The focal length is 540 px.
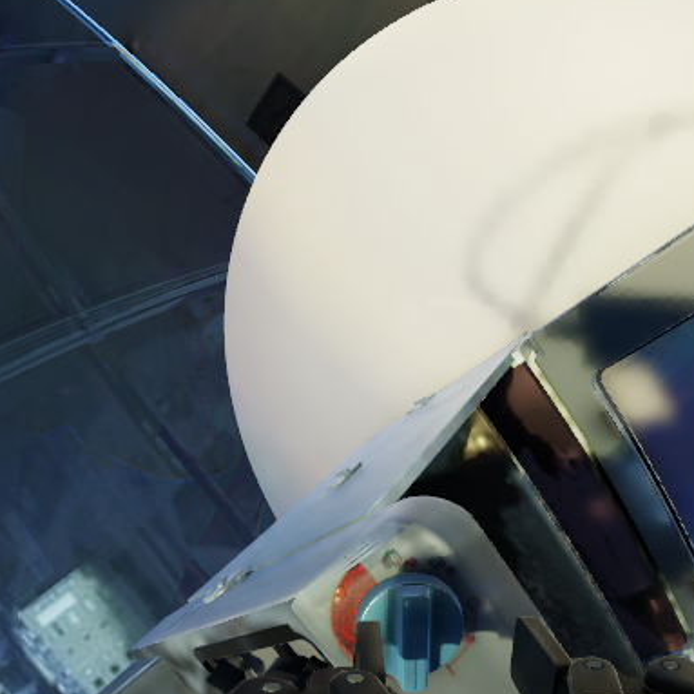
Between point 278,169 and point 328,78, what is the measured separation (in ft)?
0.38

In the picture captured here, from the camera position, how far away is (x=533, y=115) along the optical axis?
413 millimetres

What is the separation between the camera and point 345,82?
0.49 metres

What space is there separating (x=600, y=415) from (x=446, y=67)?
32.5 centimetres

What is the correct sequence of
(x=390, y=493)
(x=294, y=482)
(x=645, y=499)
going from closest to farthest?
(x=390, y=493)
(x=645, y=499)
(x=294, y=482)

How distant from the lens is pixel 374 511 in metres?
0.25

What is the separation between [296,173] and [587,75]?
1.000 feet

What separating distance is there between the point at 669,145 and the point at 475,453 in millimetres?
293

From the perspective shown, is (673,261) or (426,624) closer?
(426,624)

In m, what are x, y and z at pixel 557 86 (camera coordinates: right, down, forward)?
(0.172, -0.222, 0.394)

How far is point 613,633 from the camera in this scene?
0.35 metres

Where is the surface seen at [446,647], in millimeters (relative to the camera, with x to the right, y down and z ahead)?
(38, 108, 172)

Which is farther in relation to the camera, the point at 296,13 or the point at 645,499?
the point at 296,13

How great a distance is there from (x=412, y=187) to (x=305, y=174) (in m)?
0.12

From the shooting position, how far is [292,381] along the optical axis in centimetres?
65.4

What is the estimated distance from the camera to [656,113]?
35.8 centimetres

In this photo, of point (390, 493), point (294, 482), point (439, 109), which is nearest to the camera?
point (390, 493)

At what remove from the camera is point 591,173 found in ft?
1.33

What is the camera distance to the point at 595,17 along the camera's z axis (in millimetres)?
355

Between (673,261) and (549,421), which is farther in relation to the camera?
(549,421)

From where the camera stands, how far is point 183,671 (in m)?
0.27

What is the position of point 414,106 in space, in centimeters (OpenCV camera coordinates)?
(6.2, -22.3, 46.5)

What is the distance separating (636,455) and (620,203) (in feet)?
0.68
